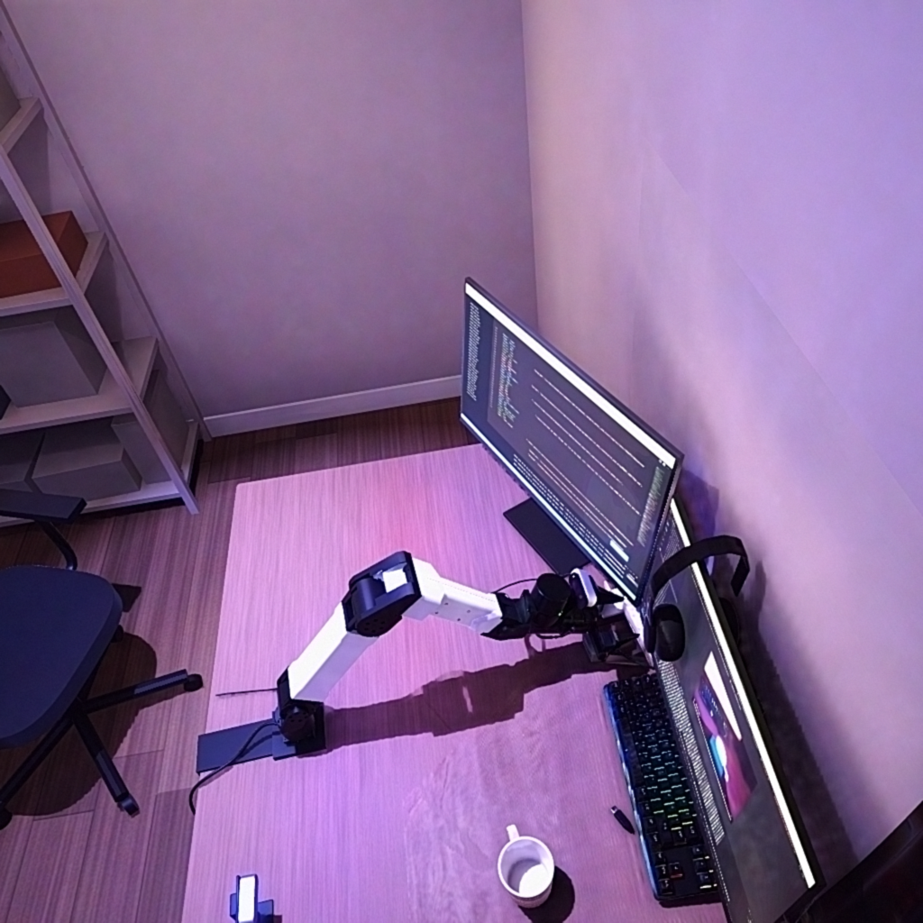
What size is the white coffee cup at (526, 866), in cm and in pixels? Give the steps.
Real size ≈ 9.8 cm
Endpoints: (517, 904), (534, 838)
Size in pixels = sqrt((534 - 517)^2 + (904 - 838)^2) = 68 px
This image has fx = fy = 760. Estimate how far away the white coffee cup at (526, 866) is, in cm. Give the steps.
Depth = focal length * real size / size in pixels = 760 * 9.8 / 68 = 109.5 cm
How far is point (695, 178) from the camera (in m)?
1.06
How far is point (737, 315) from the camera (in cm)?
99.2
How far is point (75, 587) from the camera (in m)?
2.04
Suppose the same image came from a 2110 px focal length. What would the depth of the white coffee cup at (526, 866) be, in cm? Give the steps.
Depth = focal length * real size / size in pixels = 2110 * 9.8 / 68 = 304.1 cm
